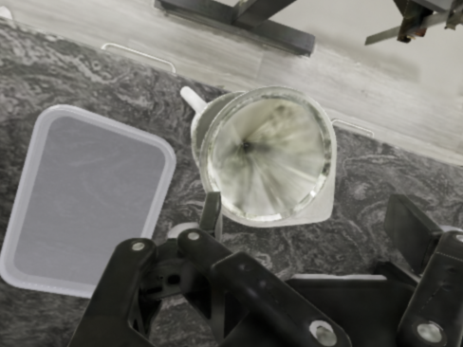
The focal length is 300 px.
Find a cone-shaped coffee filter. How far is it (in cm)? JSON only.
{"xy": [263, 155], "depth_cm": 29.1}
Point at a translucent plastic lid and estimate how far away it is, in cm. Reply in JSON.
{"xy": [95, 205], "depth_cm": 36.7}
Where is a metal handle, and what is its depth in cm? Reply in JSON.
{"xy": [169, 63], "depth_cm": 46.5}
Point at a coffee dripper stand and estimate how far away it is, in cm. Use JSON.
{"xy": [204, 116], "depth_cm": 28.7}
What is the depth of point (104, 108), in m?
0.34
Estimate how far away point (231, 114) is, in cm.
21.4
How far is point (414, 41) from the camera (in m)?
1.41
